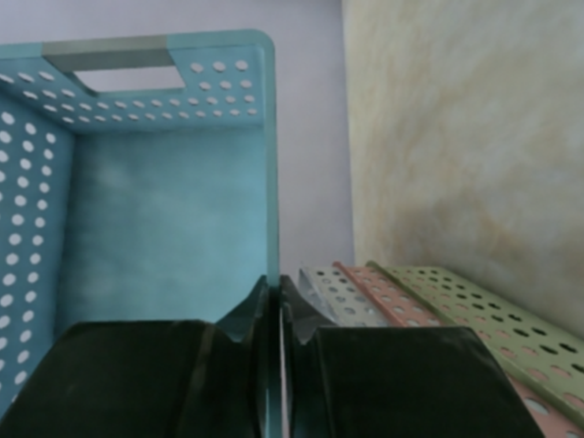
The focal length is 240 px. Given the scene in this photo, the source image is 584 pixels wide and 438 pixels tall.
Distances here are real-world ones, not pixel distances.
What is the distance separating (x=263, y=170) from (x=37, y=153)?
0.185 metres

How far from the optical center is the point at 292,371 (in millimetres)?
64

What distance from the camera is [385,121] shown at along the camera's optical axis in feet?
1.265

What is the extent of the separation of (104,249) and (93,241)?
0.013 metres

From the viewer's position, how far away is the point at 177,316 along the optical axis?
0.627 feet

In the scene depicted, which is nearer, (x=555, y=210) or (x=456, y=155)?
(x=555, y=210)

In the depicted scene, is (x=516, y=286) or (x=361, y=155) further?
(x=361, y=155)

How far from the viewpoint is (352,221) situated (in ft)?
1.627

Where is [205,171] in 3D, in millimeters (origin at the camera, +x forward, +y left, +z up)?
(210, 80, 43)

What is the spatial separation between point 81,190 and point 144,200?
0.062 metres

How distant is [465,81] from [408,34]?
5.43 inches

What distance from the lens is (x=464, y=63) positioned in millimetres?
260

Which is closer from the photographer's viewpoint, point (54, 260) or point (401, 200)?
point (54, 260)

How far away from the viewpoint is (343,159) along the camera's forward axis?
1.661 ft

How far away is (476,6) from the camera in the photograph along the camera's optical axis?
24.9cm

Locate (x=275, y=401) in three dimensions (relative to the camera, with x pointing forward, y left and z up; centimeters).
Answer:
(11.0, 0.8, -8.5)

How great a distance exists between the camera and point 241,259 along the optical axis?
0.657ft
